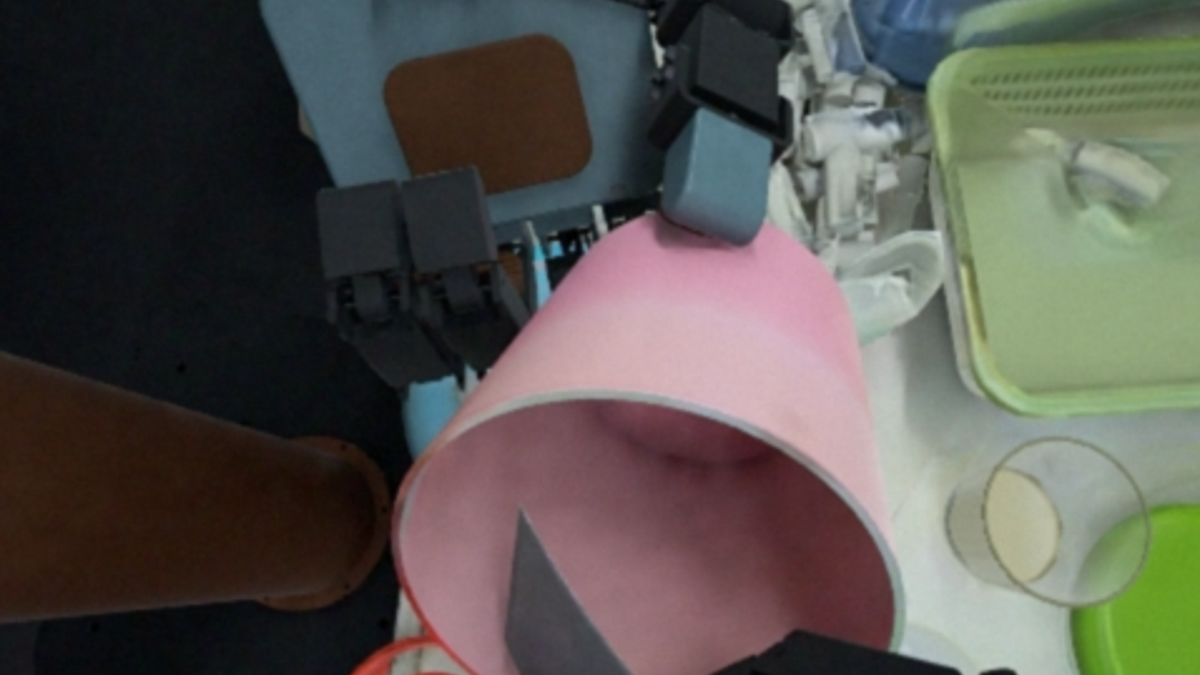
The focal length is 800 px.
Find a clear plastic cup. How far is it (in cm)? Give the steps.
Location: (1100, 525)
Opposite edges: (1026, 594), (1076, 439)
Size in pixels = √((1076 - 1026)² + (594 - 439)²) = 163 px
Physical size ≈ 8.1 cm
Distance = focal length × physical size / size in pixels = 800 × 8.1 / 163 = 39.8 cm
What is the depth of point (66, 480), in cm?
44.0
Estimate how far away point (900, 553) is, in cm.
46.3
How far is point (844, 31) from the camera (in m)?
0.479
